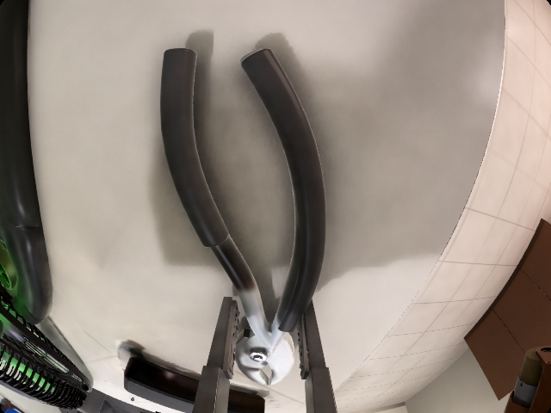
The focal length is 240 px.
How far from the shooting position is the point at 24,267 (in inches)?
4.15

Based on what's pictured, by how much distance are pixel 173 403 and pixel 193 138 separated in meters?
0.249

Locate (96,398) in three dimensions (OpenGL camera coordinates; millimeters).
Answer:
(-964, -1038, -691)

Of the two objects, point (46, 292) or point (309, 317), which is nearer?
point (309, 317)

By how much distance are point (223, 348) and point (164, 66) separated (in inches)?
4.47

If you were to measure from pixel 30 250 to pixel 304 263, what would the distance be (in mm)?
190

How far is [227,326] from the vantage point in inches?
3.87

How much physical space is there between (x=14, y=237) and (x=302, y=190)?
0.204 m

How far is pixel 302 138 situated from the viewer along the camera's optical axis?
7.3 cm

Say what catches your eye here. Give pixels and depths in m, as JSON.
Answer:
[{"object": "black flat case", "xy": [161, 385], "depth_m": 0.152}, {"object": "round fan grille", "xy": [86, 392], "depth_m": 0.198}, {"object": "pliers", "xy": [262, 339], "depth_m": 0.118}, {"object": "fan guard", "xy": [66, 362], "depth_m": 0.167}]

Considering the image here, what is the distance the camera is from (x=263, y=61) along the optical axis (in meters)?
0.064

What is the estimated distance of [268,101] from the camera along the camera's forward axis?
0.069 meters

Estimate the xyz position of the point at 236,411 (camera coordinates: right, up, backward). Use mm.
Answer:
(-38, -199, -164)

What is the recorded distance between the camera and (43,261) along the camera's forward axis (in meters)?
0.114

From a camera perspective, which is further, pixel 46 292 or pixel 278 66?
pixel 46 292

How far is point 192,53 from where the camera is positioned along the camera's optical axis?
0.211 ft

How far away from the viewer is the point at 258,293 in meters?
0.107

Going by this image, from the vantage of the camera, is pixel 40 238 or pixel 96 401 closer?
pixel 40 238
